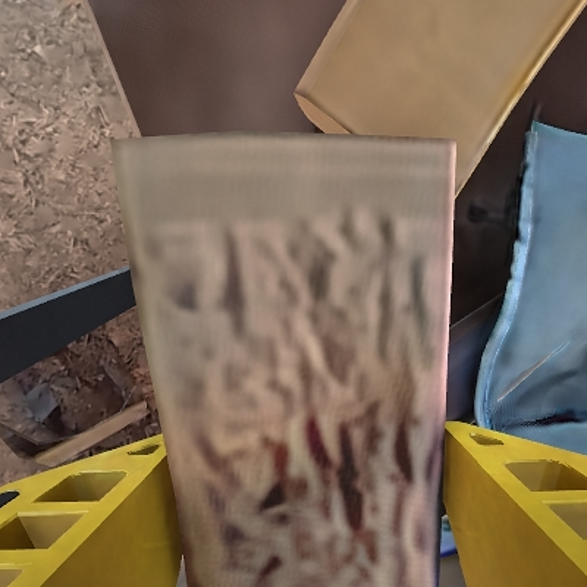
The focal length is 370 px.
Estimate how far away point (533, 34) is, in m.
0.095
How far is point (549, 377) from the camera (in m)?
0.161
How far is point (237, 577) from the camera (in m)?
0.080
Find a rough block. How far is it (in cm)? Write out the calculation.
Pixel: (295, 455)
Opposite edges: (147, 358), (447, 358)
Apparent span = 447 − 147 = 300 px
True span ≈ 5.7 cm
Distance = focal length × true span ÷ apparent span = 370 × 5.7 ÷ 300 = 7.0 cm
